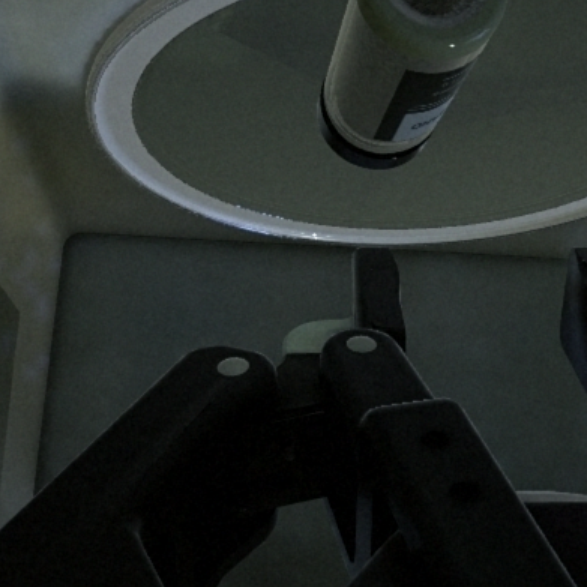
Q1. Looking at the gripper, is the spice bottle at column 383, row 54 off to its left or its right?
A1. Left.

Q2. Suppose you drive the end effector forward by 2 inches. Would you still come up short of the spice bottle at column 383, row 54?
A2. Yes.

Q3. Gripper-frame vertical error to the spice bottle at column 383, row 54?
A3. 1.2 inches up.

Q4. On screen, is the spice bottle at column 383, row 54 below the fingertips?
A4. No.

